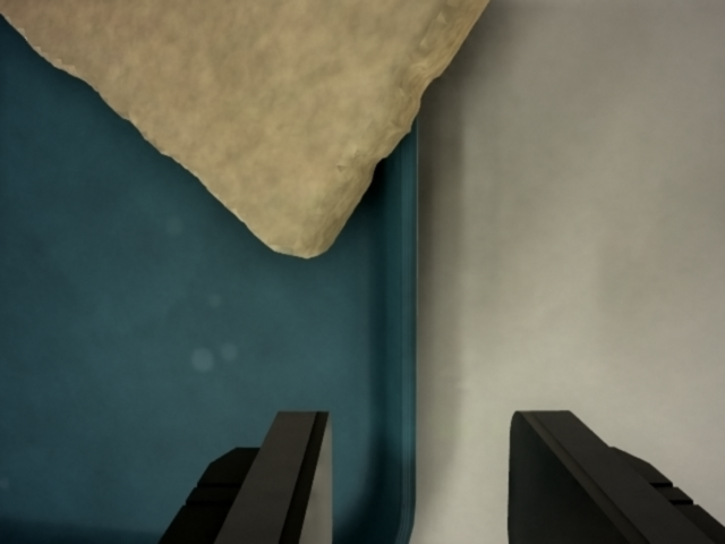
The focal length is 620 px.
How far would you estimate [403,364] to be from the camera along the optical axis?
11.7cm

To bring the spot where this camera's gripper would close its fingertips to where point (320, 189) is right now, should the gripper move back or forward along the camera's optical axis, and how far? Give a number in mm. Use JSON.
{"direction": "forward", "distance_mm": 27}

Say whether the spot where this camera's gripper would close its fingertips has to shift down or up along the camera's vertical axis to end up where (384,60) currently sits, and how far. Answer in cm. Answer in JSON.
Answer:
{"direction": "up", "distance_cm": 6.3}

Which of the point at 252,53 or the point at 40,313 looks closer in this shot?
the point at 252,53

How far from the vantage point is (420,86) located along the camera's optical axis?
0.106 m

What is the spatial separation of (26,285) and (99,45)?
63 millimetres

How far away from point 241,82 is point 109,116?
0.159ft

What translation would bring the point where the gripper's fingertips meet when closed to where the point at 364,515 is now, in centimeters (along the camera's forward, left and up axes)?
(6.0, 0.8, -2.5)

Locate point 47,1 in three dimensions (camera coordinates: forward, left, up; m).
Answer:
(0.124, 0.063, 0.054)

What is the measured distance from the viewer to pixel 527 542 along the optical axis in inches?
3.00

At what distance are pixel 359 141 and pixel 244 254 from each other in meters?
0.049

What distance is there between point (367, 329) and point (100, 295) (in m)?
0.064

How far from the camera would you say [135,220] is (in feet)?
0.467

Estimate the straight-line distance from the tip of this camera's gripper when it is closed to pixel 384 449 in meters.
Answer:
0.056

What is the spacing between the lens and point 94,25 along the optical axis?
12.0 cm

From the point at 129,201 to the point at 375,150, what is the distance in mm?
67

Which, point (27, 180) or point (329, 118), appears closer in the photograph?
point (329, 118)

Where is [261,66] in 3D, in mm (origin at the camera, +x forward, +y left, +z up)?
(107, 18, 36)

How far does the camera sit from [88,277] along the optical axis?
0.479 feet

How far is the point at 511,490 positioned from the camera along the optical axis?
0.084 m

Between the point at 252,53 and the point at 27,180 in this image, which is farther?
the point at 27,180

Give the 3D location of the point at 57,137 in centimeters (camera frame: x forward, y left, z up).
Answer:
(14.4, 7.1, 3.1)

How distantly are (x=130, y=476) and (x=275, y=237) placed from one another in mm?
80

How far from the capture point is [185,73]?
0.371ft

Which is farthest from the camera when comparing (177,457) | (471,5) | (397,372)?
(177,457)

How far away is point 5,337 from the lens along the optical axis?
0.152m

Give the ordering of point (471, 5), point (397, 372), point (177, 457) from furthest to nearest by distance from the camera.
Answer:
point (177, 457)
point (397, 372)
point (471, 5)
